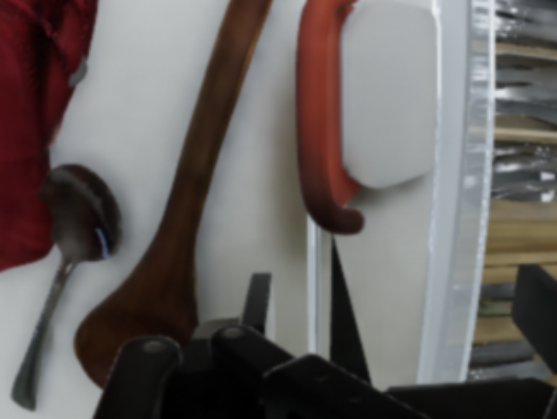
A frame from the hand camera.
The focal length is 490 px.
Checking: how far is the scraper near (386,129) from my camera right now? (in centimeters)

~17.0cm

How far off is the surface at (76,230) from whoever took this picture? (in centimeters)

~21.2cm

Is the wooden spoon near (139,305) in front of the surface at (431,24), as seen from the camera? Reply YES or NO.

NO

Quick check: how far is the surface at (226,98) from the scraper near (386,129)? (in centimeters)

~6.1cm

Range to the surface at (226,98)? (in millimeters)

~182mm

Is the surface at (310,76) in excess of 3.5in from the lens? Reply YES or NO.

YES

